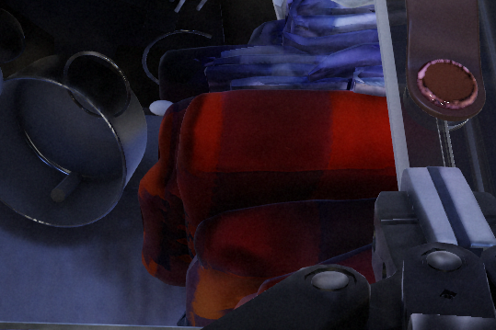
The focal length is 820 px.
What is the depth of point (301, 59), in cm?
32.2
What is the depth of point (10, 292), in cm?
43.7
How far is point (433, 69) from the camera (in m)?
0.202
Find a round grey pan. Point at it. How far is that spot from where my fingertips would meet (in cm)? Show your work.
Where the fingertips would meet: at (422, 215), depth ≈ 17.0 cm
Round grey pan: at (80, 141), depth ≈ 44.5 cm
Forward = object depth − fingertip depth = 44.5 − 17.0 = 27.5 cm
Right of the fingertips ≈ -14.3 cm
Down from the fingertips ≈ -0.5 cm
Distance = √(forward² + right² + down²) = √(27.5² + (-14.3)² + (-0.5)²) = 31.0 cm
